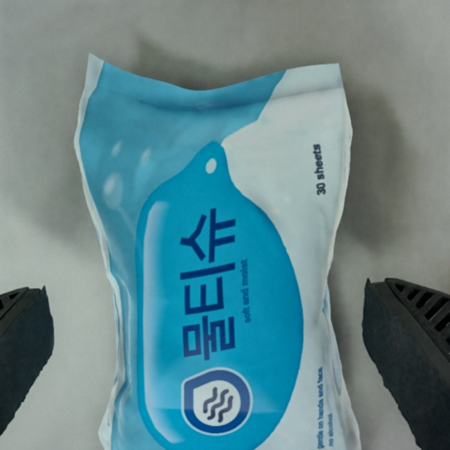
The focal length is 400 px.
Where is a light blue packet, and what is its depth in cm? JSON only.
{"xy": [199, 242], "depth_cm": 10.5}
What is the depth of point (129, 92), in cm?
12.9
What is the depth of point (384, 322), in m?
0.105
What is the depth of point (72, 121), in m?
0.164
